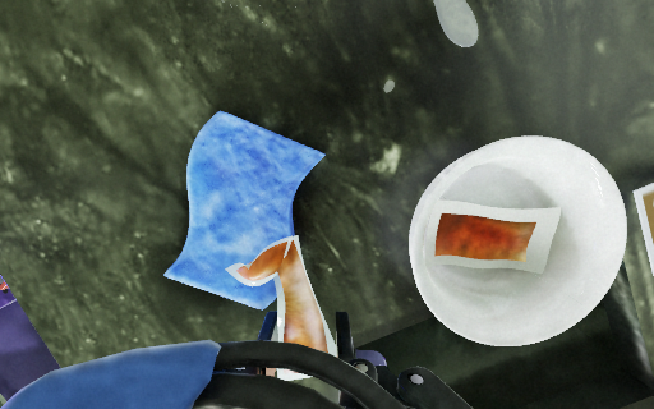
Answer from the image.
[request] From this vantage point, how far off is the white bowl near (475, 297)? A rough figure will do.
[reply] 21 cm.
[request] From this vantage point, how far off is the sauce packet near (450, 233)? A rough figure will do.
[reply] 20 cm.
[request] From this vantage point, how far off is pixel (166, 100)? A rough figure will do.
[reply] 19 cm.
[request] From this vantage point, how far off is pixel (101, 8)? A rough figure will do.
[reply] 18 cm.
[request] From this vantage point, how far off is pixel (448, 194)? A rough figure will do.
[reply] 21 cm.
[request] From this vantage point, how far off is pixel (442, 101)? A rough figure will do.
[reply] 20 cm.
